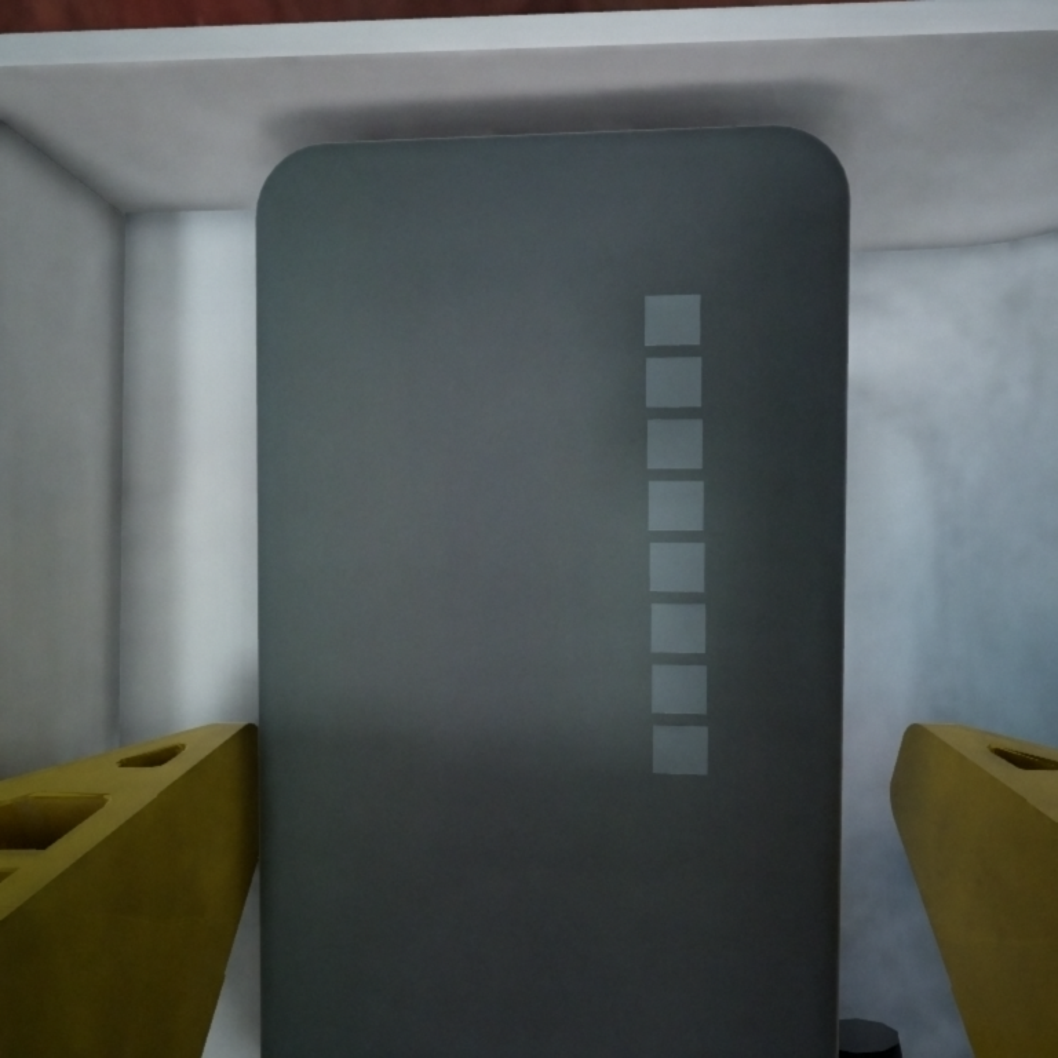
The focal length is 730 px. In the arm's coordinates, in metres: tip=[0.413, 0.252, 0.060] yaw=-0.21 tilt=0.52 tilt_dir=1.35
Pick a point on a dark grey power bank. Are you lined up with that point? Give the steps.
Dark grey power bank: pixel (572, 358)
Where the gripper would land: (574, 735)
Error right in the image ≈ 0.001 m
Error up in the image ≈ 0.049 m
Image right, in the arm's axes = (cos(yaw), sin(yaw)) = (cos(-0.21), sin(-0.21)) = (0.978, -0.208)
Image up, in the arm's axes = (-sin(yaw), cos(yaw)) = (0.208, 0.978)
Move = error right * image right + error up * image up = 0.001 * (0.978, -0.208) + 0.049 * (0.208, 0.978) = (0.011, 0.048) m
New position = tip + move = (0.413, 0.252) + (0.011, 0.048) = (0.424, 0.300) m
Length of the move = sqrt(0.011^2 + 0.048^2) = 0.049 m
Lined up (within 0.02 m)? 0.049 >= 0.02, so no
